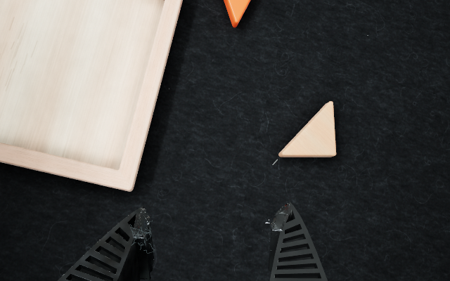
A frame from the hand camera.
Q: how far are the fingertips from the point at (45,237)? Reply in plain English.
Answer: It's 12.5 cm.
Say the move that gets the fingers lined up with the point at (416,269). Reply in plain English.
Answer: 11.9 cm to the right and 10.3 cm down to line up with the point at (416,269).
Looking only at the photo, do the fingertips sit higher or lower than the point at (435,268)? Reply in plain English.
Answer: In the photo, the fingertips appear higher than the point at (435,268).
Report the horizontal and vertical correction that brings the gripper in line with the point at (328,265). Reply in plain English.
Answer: Go 6.4 cm to the right and 9.4 cm down.
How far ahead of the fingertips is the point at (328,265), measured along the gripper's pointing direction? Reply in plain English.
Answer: 6.9 cm from the fingertips.
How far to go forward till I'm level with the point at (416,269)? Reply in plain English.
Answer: Something like 7.4 cm.
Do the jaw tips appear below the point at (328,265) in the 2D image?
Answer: No.
